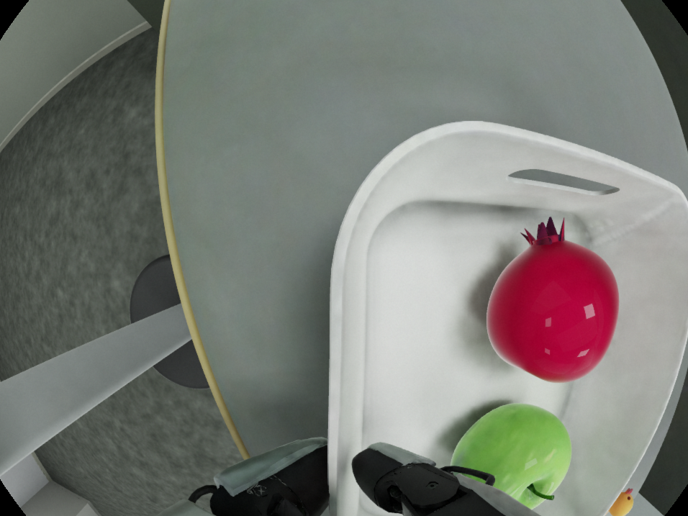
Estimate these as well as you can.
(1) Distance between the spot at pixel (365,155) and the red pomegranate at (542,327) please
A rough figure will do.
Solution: Around 13 cm.
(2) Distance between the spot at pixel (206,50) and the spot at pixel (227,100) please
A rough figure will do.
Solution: Around 5 cm.
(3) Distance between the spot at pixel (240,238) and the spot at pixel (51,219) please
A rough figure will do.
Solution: Around 173 cm.
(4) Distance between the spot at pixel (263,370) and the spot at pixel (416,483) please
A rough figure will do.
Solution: Around 12 cm.
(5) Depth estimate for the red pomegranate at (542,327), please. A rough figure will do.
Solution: Around 10 cm.
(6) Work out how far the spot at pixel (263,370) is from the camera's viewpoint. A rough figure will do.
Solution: Around 16 cm.
